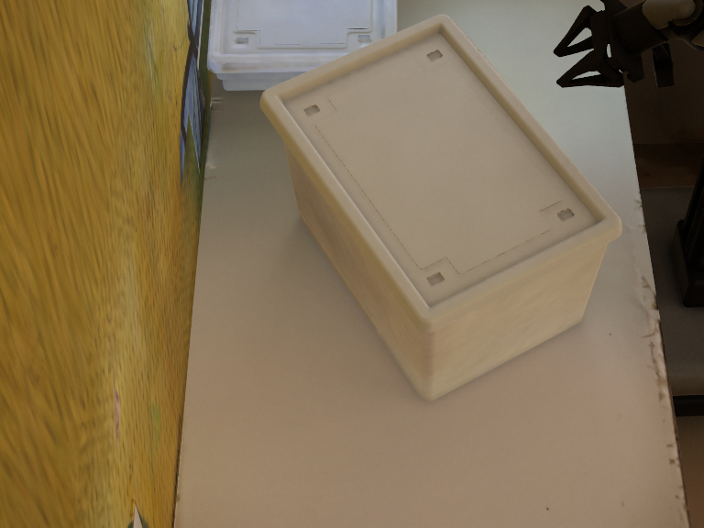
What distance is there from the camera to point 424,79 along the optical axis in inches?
79.70

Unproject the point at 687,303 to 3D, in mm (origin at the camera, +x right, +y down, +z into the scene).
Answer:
(652, 77, 2718)

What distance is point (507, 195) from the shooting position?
1904 millimetres

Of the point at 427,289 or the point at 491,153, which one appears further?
the point at 491,153

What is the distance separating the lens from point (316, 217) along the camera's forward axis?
211.6 cm

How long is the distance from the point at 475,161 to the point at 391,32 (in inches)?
18.30

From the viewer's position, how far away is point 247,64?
7.522ft

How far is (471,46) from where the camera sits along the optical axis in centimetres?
204.4

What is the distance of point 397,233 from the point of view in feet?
6.141

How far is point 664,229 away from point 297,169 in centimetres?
104.2

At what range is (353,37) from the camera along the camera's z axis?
233.3cm

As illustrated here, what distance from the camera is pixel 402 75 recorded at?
202.9 centimetres

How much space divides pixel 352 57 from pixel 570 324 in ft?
1.687

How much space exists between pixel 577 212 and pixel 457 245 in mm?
172

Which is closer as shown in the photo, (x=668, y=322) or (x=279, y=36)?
(x=279, y=36)

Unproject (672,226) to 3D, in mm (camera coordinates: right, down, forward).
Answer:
(650, -75, 2841)

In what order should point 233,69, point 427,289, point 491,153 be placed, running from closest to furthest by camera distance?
point 427,289 → point 491,153 → point 233,69
